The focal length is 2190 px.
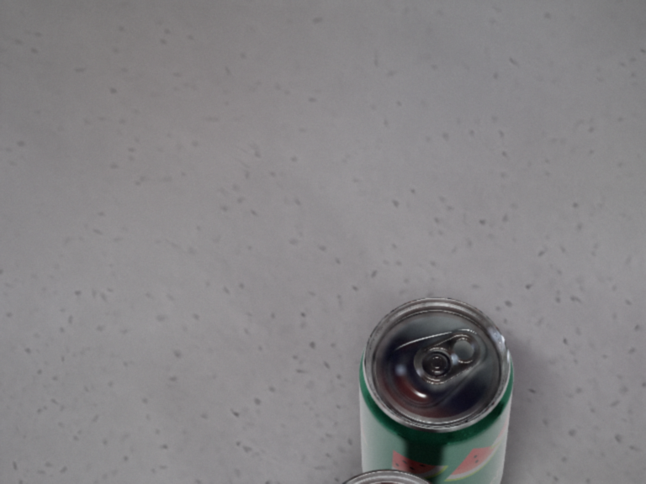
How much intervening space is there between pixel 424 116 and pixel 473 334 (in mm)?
185

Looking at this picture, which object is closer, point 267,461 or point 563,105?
point 267,461

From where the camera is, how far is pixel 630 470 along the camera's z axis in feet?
2.928

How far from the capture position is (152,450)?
2.961 ft

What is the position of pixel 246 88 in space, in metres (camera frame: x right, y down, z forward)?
(-0.035, -0.069, 0.983)

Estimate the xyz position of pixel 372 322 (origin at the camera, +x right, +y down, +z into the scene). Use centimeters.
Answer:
(2.1, 3.4, 92.7)

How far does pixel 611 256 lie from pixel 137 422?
8.43 inches

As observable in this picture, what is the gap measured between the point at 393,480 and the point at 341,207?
7.69 inches

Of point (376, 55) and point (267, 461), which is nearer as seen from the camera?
point (267, 461)

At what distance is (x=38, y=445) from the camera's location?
0.905 m

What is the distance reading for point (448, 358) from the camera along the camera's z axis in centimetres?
80.5

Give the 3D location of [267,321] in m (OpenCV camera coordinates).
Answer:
(-0.024, 0.034, 0.929)

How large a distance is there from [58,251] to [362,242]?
5.17 inches

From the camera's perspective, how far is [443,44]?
3.251ft

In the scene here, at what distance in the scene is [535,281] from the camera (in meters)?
0.934

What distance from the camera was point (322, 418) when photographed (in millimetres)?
907

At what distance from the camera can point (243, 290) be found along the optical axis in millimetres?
936

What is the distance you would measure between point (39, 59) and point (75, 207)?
7.9cm

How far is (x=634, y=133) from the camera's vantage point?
0.966m

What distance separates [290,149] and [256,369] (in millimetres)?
107
